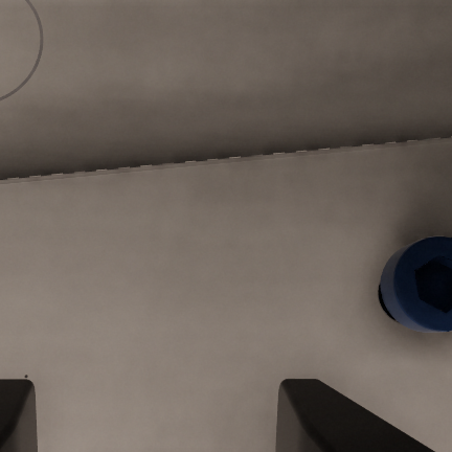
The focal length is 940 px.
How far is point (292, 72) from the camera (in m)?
0.158
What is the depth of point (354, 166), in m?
0.141
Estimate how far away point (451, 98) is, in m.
0.157
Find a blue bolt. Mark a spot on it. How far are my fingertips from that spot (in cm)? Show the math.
Where the fingertips would meet: at (156, 425), depth: about 10.3 cm
Blue bolt: at (414, 298), depth: about 12.4 cm
Forward = object depth - fingertip depth = 12.4 - 10.3 = 2.1 cm
Right of the fingertips: about 3.4 cm
Down from the fingertips: about -1.2 cm
Distance = sqrt(forward^2 + right^2 + down^2) = sqrt(2.1^2 + 3.4^2 + (-1.2)^2) = 4.2 cm
